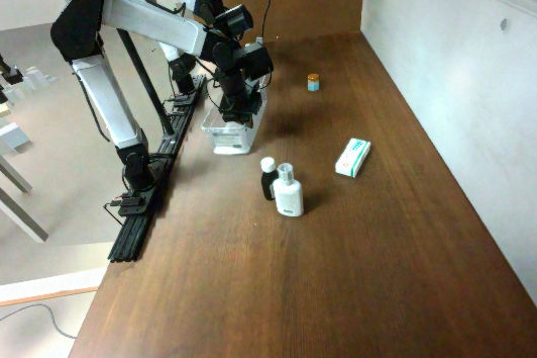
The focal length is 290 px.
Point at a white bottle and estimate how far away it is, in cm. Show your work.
Position in the image: (285, 203)
Edge pixels: (275, 198), (302, 196)
Apparent span = √((302 − 275)² + (198 − 196)²) = 27 px
True span ≈ 6.2 cm
Depth = focal length × true span / apparent span = 290 × 6.2 / 27 = 66.6 cm
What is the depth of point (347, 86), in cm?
107.7
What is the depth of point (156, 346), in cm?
51.4
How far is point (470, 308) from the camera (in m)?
0.490
